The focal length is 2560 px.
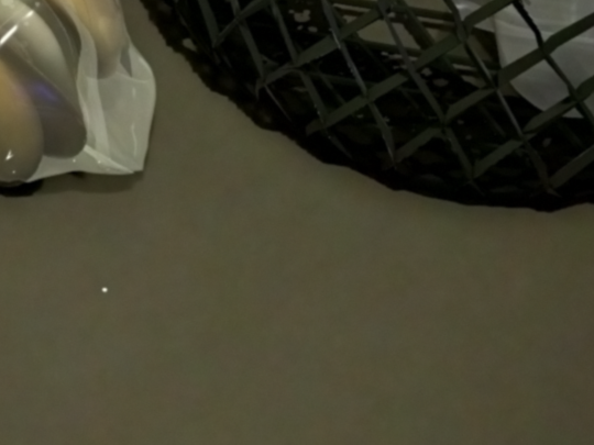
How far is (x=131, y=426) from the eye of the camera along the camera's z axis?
1.054ft

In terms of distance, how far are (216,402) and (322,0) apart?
5.3cm

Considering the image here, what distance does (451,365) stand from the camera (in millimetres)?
331

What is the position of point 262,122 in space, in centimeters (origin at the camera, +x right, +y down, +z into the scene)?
(-0.5, -1.4, 36.0)

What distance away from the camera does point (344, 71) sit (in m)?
0.36

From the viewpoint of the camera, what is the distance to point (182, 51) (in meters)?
0.37

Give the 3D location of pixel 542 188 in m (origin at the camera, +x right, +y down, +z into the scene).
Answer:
(0.033, -0.005, 0.346)

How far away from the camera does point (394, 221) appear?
0.35 meters

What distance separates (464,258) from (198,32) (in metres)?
0.05

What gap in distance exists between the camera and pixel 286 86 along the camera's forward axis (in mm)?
359

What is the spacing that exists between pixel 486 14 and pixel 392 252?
0.140 ft

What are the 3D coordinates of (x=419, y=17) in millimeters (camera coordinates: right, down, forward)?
(18, -30, 377)

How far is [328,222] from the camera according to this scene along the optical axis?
1.140 feet

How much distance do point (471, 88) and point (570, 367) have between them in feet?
0.16

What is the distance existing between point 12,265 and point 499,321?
6.5 cm

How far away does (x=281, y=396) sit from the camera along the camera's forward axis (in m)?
0.33

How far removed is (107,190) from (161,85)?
22 millimetres

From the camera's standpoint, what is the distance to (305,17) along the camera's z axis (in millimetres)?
376
